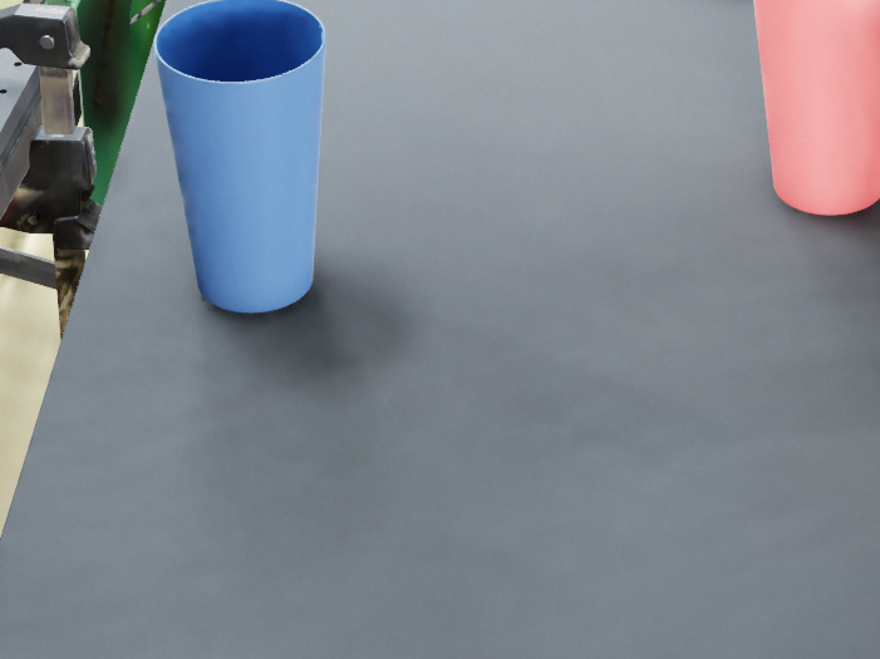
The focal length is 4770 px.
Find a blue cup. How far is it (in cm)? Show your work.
Location: (207, 53)
Edge pixels: (173, 154), (320, 154)
Span in the image = 320 − 173 = 147 px
Actual span ≈ 7.5 cm
Depth = focal length × actual span ÷ span in the image = 4770 × 7.5 ÷ 147 = 243.4 cm
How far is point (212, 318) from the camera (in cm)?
247.2
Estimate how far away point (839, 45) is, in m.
2.483
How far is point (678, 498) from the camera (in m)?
2.330
